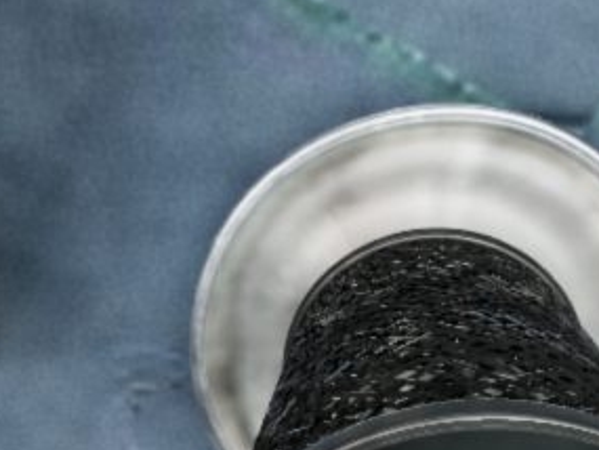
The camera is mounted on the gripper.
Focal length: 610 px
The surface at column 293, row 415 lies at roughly 97 millimetres from the camera.
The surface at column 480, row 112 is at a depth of 144 millimetres.
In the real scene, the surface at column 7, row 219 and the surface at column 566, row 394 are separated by 159 millimetres, point to point.
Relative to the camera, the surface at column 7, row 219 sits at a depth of 183 millimetres.
